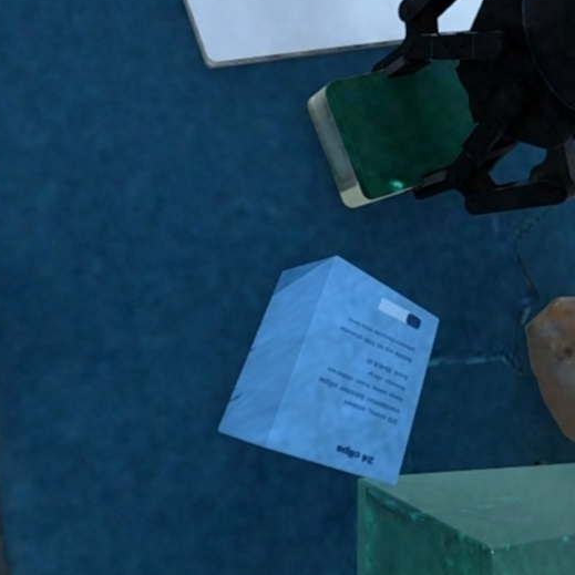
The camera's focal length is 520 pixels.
the point at (342, 382) camera distance: 240 mm.
which farther the point at (517, 26) vs the point at (206, 11): The point at (206, 11).
direct distance the small light blue box seen at (326, 380)–the point at (369, 342): 30 mm.
